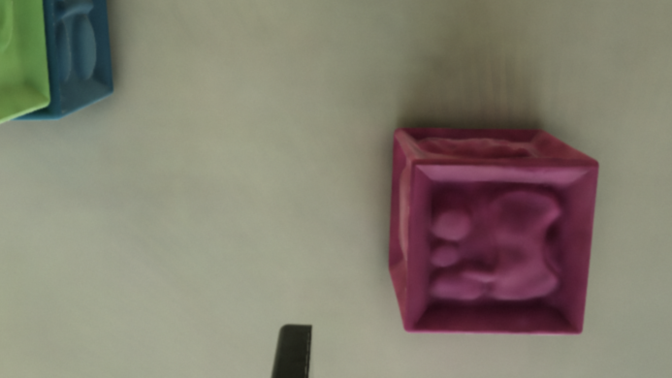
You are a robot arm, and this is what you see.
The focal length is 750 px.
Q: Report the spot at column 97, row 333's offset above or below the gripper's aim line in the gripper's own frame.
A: down: 0.048 metres
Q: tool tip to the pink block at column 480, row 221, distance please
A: approx. 0.056 metres
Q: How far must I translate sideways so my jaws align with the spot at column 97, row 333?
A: left: 0.126 metres
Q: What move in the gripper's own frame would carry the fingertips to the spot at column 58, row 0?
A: left: 0.115 metres, up: 0.076 metres, forward: 0.069 metres
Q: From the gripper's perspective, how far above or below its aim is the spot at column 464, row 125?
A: up: 0.033 metres
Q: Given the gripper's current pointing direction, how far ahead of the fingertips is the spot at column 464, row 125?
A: approx. 0.106 metres
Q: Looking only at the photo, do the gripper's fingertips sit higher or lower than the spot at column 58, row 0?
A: lower
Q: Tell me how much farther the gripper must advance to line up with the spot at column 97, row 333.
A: approx. 0.105 metres
